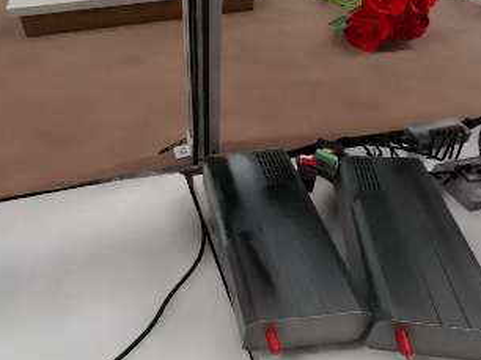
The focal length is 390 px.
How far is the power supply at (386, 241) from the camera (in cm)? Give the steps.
True size ≈ 24.3 cm
Opposite edges: (341, 158), (451, 358)
Size in pixels = √((451 - 341)² + (358 - 158)²) = 228 px
Distance = focal length × true size / size in pixels = 390 × 24.3 / 228 = 41.6 cm
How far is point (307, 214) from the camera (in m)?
0.432
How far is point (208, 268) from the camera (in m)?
0.452
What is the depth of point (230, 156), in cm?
51.2
